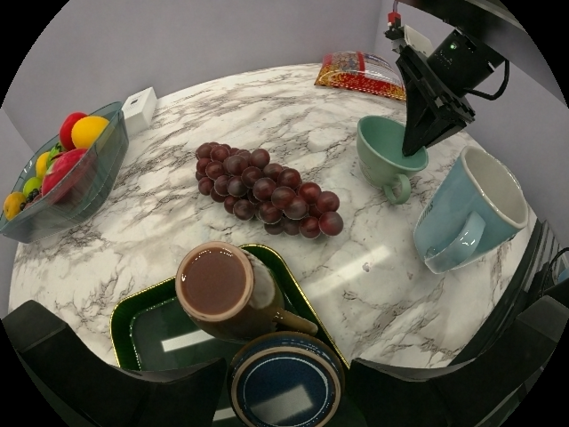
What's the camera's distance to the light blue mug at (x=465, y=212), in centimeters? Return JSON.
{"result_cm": 11.0}
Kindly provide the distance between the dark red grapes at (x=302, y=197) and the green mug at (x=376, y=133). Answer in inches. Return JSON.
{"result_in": 5.9}
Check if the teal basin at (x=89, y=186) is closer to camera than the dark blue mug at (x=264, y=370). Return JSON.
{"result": false}
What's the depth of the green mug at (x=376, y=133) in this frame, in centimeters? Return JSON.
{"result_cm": 23.8}
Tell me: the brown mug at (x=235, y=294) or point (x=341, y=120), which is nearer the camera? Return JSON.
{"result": "brown mug at (x=235, y=294)"}
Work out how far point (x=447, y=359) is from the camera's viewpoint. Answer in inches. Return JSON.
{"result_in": 4.9}
